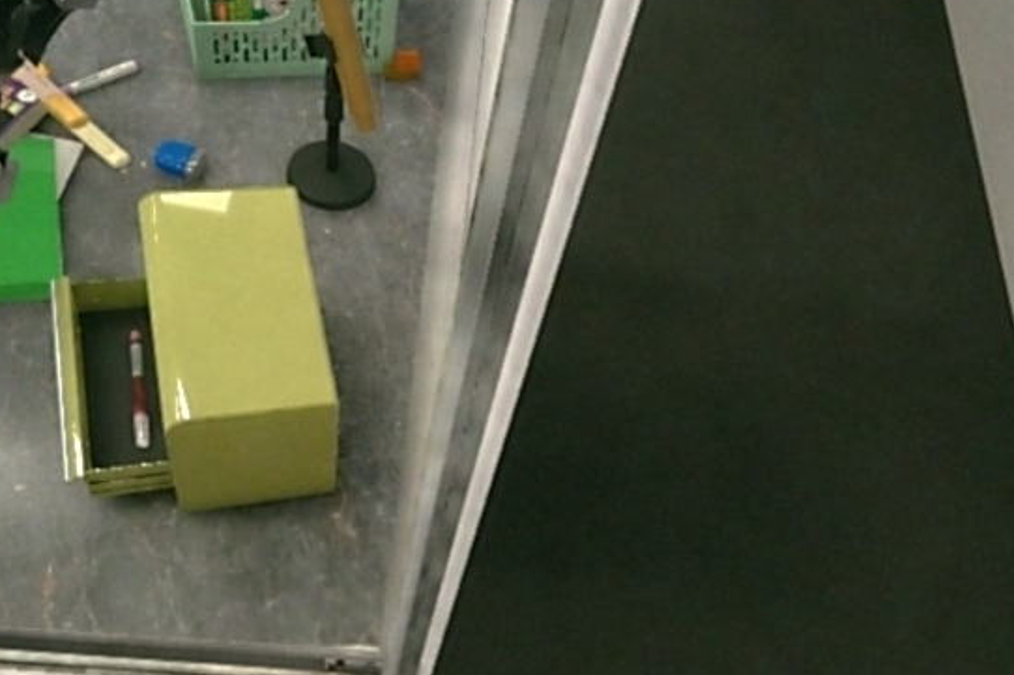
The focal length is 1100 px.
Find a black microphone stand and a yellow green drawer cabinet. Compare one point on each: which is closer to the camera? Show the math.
Black microphone stand: at (339, 163), depth ≈ 141.5 cm
Yellow green drawer cabinet: at (219, 307), depth ≈ 107.3 cm
Depths: 107.3 < 141.5
Closer to the camera: yellow green drawer cabinet
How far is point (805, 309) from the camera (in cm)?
257.2
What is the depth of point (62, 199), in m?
1.299
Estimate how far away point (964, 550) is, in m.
2.349
